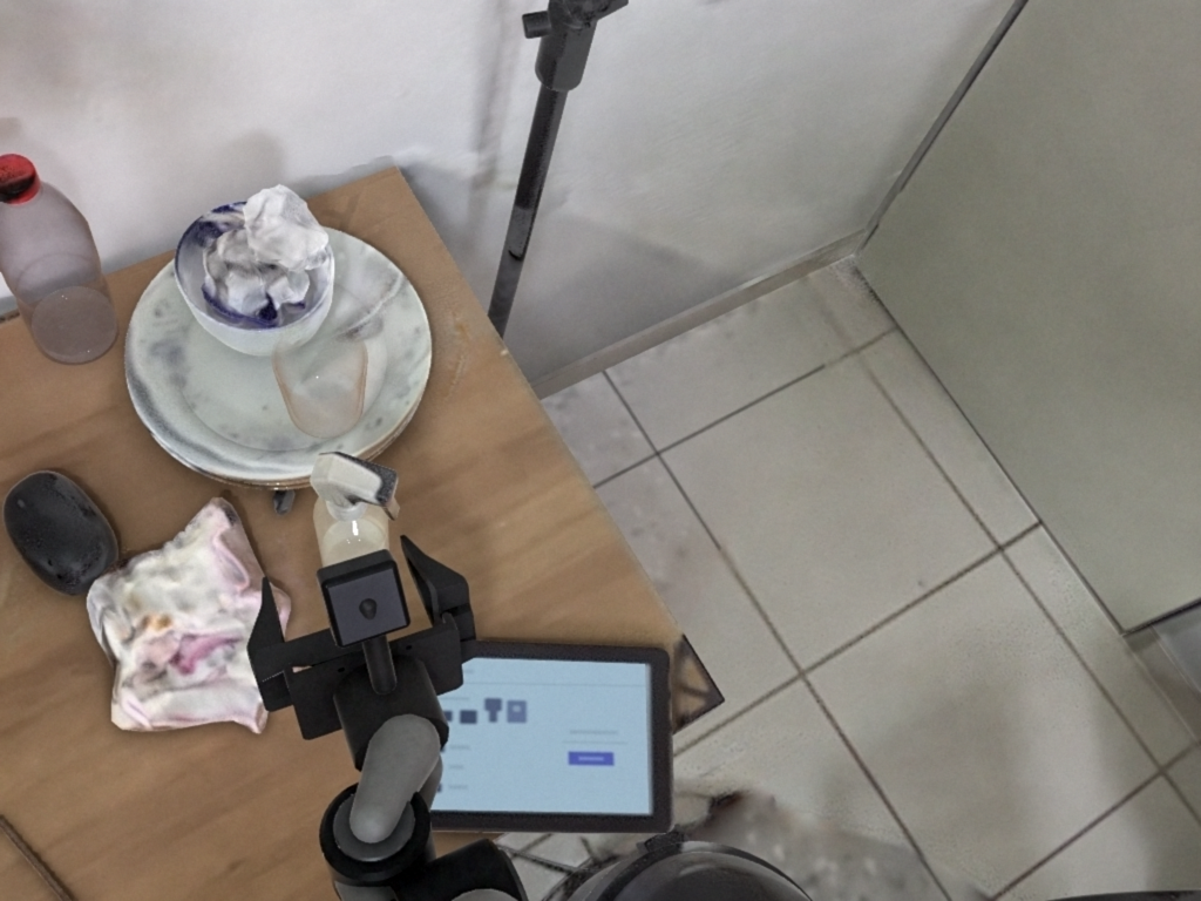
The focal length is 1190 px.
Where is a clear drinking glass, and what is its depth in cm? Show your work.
Location: (331, 368)
Edge pixels: (280, 391), (368, 361)
Size in pixels = √((368 − 280)² + (391 − 361)²) = 93 px
True size ≈ 6.6 cm
Depth = focal length × true size ÷ size in pixels = 1190 × 6.6 ÷ 93 = 84.5 cm
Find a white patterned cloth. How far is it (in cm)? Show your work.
Location: (181, 643)
Edge pixels: (174, 538), (179, 728)
Size in pixels = √((179 − 174)² + (728 − 538)²) = 190 px
True size ≈ 13.3 cm
Depth = focal length × true size ÷ size in pixels = 1190 × 13.3 ÷ 190 = 83.3 cm
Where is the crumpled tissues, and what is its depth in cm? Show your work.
Location: (250, 259)
Edge pixels: (220, 317), (311, 214)
Size in pixels = √((311 − 220)² + (317 − 214)²) = 137 px
True size ≈ 10.3 cm
Depth = focal length × true size ÷ size in pixels = 1190 × 10.3 ÷ 137 = 89.5 cm
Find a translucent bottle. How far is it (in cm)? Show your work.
Location: (59, 278)
Edge pixels: (10, 289), (99, 260)
Size in pixels = √((99 − 10)² + (289 − 260)²) = 94 px
True size ≈ 6.2 cm
Depth = focal length × true size ÷ size in pixels = 1190 × 6.2 ÷ 94 = 78.5 cm
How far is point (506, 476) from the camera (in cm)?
94.4
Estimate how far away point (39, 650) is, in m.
0.836
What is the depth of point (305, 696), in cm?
68.5
